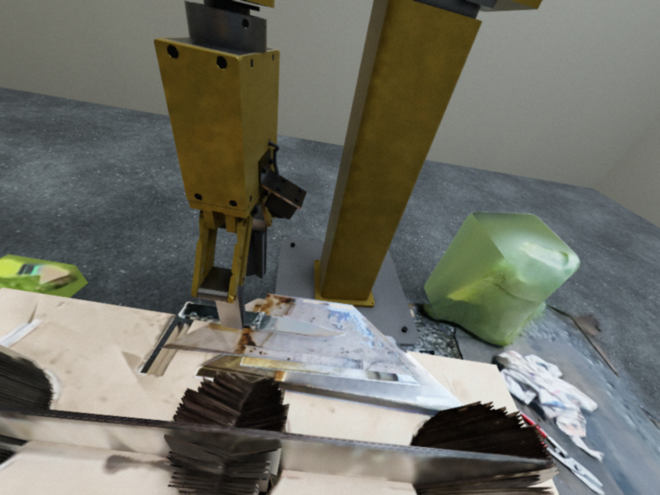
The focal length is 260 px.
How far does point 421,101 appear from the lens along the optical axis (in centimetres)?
48.1

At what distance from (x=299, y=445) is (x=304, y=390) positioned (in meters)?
0.095

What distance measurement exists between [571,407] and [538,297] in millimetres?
285

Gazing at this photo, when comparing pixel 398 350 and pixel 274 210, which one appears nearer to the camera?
pixel 274 210

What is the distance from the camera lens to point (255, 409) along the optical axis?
9.11 inches

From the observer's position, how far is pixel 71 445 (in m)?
0.231

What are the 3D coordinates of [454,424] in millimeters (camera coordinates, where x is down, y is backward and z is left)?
(179, -262, -126)

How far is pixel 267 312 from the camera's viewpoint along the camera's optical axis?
0.352m

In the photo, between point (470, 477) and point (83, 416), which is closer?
point (83, 416)

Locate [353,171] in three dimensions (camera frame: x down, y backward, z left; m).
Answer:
(-0.163, -0.567, -0.051)

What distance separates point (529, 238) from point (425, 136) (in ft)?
1.425

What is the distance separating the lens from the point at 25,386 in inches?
9.68

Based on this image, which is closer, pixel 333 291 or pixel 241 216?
pixel 241 216

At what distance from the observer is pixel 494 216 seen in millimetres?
757

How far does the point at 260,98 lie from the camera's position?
16.8 cm

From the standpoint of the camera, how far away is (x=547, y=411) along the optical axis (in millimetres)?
689

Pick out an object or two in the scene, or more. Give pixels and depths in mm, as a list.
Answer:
- rusty metal sheet [217,336]: 319 mm
- red handled tin snips [565,458]: 615 mm
- white rag [548,401]: 691 mm

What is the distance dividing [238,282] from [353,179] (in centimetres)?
42.5
